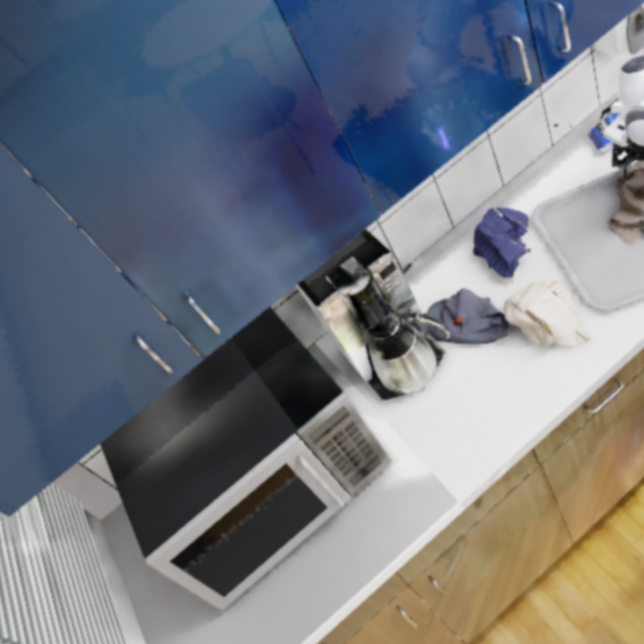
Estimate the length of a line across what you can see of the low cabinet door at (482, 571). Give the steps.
Physical span: about 42.5 cm
Edge pixels: (437, 615), (555, 503)
Span in pixels = sqrt((555 - 437)^2 + (615 - 503)^2) = 163 px
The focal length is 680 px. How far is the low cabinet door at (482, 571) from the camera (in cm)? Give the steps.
Depth = focal length * physical span / span in pixels = 680 * 42.5 / 163 = 177.3 cm
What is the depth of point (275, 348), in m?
1.540
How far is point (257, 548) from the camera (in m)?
1.464
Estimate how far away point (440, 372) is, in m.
1.710
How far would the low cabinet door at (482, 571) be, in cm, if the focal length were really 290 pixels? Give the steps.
Depth = focal length * physical span / span in pixels = 290 * 42.5 / 163 = 75.6 cm
